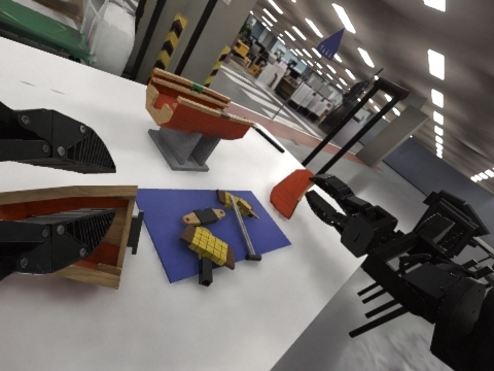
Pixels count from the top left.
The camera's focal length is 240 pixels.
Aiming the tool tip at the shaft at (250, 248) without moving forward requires 13.6 centimeters right and 8.1 centimeters down.
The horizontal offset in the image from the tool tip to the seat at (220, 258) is 9.4 centimeters right.
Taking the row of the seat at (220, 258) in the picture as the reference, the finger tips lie above it.
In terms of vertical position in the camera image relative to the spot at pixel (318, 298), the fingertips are further up.
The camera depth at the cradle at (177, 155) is 40.1 centimeters.
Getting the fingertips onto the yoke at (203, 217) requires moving 7.0 centimeters right, 3.6 centimeters down and 14.3 centimeters forward.
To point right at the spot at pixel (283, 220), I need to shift 22.0 centimeters right and 5.8 centimeters down.
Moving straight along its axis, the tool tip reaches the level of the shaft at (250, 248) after 15.8 centimeters.
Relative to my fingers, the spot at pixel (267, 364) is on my right.
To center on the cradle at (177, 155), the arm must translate right.
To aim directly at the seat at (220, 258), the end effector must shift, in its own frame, down.
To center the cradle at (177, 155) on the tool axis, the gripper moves 2.1 centimeters right and 6.0 centimeters up.
